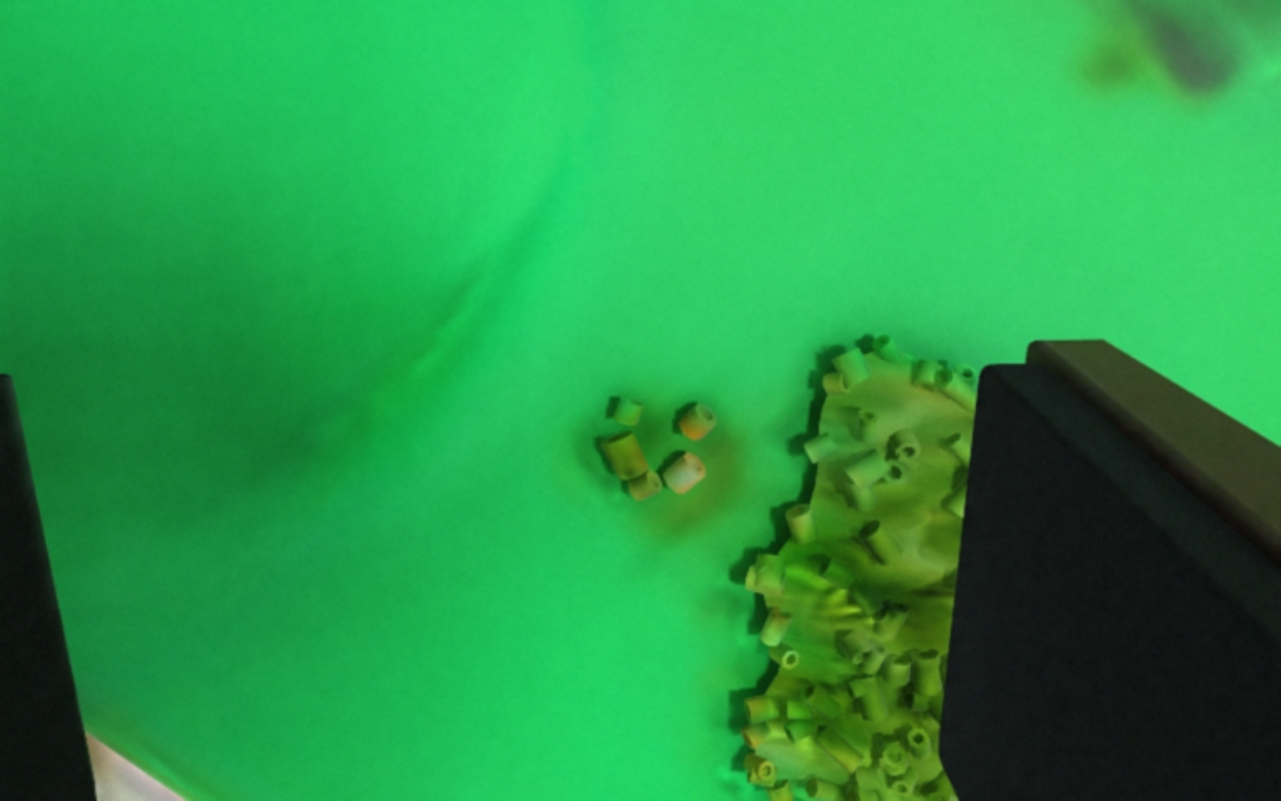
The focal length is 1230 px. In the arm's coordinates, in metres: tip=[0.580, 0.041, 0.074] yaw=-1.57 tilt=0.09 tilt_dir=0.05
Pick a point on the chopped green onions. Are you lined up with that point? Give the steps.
Chopped green onions: pixel (886, 588)
Spot straight below the gripper: (543, 236)
Offset right in the image ~ 0.057 m
Offset up in the image ~ -0.058 m
Image right, in the arm's axes = (cos(yaw), sin(yaw)) = (cos(-1.57), sin(-1.57)) = (0.001, -1.000)
Image up, in the arm's axes = (-sin(yaw), cos(yaw)) = (1.000, 0.001)
Move = offset right * image right + offset up * image up = 0.057 * (0.001, -1.000) + (-0.058) * (1.000, 0.001) = (-0.058, -0.057) m
Target = tip + move = (0.580, 0.041) + (-0.058, -0.057) = (0.522, -0.016) m
Length of the move = sqrt((-0.058)**2 + (-0.057)**2) = 0.081 m
Lined up (within 0.02 m)? 0.081 >= 0.02, so no
